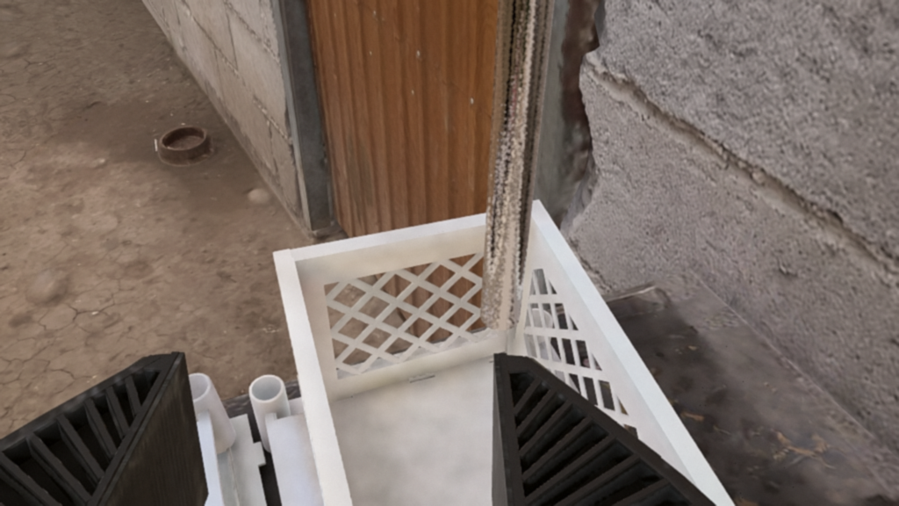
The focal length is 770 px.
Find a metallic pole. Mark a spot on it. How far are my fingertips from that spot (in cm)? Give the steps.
Where the fingertips would meet: at (386, 411), depth ≈ 11.3 cm
Metallic pole: at (507, 226), depth ≈ 26.1 cm
Ahead = object depth - fingertip depth = 26.1 - 11.3 = 14.8 cm
Right of the fingertips ≈ 2.9 cm
Down from the fingertips ≈ -3.2 cm
Distance = sqrt(ahead^2 + right^2 + down^2) = sqrt(14.8^2 + 2.9^2 + (-3.2)^2) = 15.4 cm
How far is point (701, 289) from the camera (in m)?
0.58
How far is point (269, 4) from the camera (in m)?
1.48
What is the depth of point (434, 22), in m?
0.95
